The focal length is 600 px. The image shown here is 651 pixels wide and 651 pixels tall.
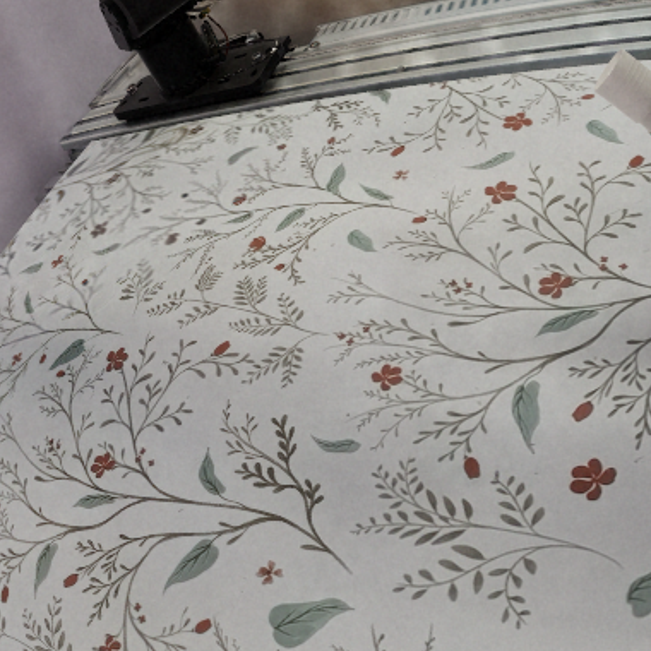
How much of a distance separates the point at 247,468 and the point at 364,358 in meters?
0.076

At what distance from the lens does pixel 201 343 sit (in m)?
0.340

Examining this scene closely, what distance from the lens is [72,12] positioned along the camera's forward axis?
634mm

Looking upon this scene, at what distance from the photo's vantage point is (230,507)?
0.266 metres

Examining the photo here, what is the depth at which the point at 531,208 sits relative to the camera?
298 mm

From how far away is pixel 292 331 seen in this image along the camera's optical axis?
31.7 centimetres

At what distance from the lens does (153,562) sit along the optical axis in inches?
10.29

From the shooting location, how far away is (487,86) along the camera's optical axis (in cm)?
37.6

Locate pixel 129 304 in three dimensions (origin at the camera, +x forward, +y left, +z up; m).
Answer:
(0.392, 0.133, 0.012)

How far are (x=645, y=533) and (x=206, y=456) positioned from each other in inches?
7.85

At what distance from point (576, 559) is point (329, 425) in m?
0.125

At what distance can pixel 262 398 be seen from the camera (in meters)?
0.298

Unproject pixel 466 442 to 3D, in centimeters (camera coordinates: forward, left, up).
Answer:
(24.0, -5.8, -4.9)

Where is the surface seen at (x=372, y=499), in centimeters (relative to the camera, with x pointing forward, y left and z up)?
(24.2, -2.0, -7.3)

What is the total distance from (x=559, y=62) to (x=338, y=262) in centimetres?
21.5

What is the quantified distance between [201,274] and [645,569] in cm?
30.1

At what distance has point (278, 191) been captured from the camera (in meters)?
0.401
